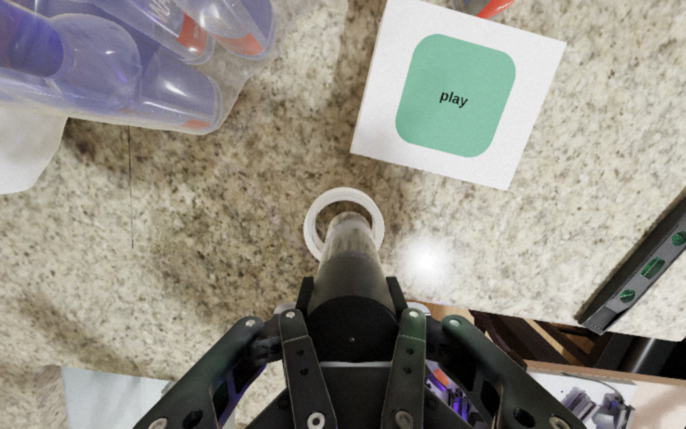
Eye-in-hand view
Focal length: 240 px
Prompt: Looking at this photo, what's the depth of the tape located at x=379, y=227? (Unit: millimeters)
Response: 293 mm.

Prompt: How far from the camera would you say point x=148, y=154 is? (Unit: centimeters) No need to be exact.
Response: 30 cm.

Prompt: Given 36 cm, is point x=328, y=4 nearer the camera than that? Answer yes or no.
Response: Yes.

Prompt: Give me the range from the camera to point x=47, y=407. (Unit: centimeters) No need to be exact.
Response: 42 cm.

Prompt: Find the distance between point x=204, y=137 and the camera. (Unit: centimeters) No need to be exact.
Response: 30 cm.

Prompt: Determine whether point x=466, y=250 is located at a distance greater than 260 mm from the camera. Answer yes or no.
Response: Yes.

